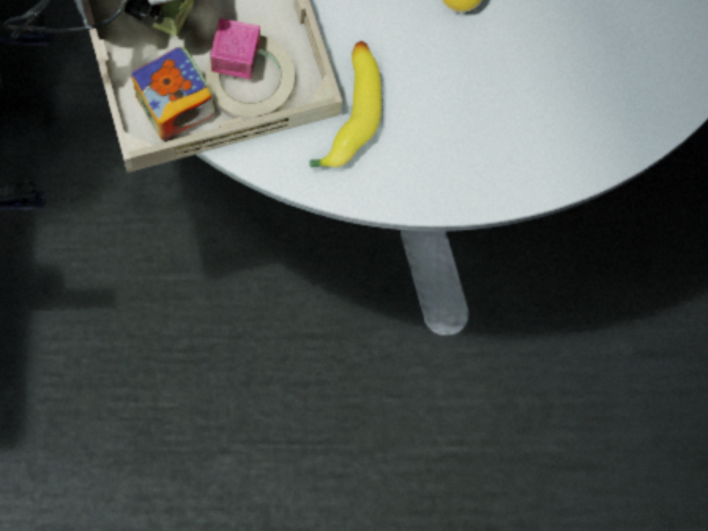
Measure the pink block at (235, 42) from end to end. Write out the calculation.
Actual size ≈ 7.1 cm
Endpoints: (229, 75), (240, 22)
Size in the image = √((240 − 229)² + (75 − 22)²) = 54 px
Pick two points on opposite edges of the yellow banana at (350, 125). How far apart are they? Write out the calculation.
Actual size ≈ 14.7 cm
Endpoints: (335, 166), (375, 61)
Size in the image = √((375 − 335)² + (166 − 61)²) = 112 px
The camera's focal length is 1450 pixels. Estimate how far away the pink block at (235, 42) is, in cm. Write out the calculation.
Distance = focal length × actual size ÷ size in the image = 1450 × 7.1 ÷ 54 = 190.6 cm
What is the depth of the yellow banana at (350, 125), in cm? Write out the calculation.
Distance = focal length × actual size ÷ size in the image = 1450 × 14.7 ÷ 112 = 190.3 cm
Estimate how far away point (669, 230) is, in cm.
252.6
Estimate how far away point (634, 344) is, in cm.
246.5
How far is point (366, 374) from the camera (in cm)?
246.2
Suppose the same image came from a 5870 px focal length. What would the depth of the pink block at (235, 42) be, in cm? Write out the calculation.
Distance = focal length × actual size ÷ size in the image = 5870 × 7.1 ÷ 54 = 771.8 cm
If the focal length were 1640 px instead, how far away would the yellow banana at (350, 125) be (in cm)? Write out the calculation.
Distance = focal length × actual size ÷ size in the image = 1640 × 14.7 ÷ 112 = 215.2 cm
